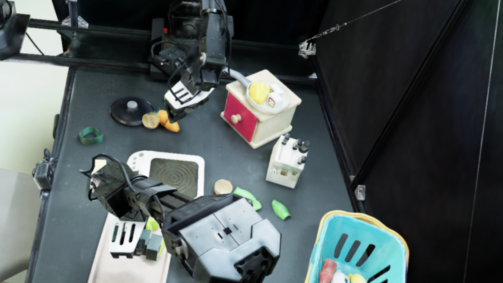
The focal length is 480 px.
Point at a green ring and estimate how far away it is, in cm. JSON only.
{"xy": [95, 141], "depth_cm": 117.4}
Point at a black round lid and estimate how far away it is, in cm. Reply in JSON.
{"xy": [128, 112], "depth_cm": 125.5}
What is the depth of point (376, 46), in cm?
117.1
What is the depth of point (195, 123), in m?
1.296
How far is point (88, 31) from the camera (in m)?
1.453
